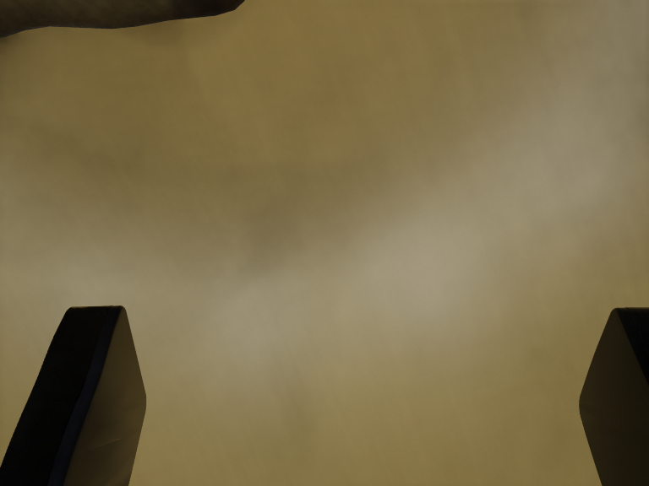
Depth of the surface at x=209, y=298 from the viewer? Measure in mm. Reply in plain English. The surface at x=209, y=298 is at a depth of 256 millimeters.
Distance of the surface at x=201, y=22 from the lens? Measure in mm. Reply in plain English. The surface at x=201, y=22 sits 229 millimeters from the camera.
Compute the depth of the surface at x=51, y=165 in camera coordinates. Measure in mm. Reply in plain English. The surface at x=51, y=165 lies at roughly 246 millimeters from the camera.
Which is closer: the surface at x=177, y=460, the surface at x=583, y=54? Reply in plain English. When the surface at x=177, y=460 and the surface at x=583, y=54 are compared by distance to the camera, the closer is the surface at x=583, y=54.
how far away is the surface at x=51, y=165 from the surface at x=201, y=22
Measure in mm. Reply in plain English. The segment joining the surface at x=201, y=22 and the surface at x=51, y=165 has a length of 70 millimeters.
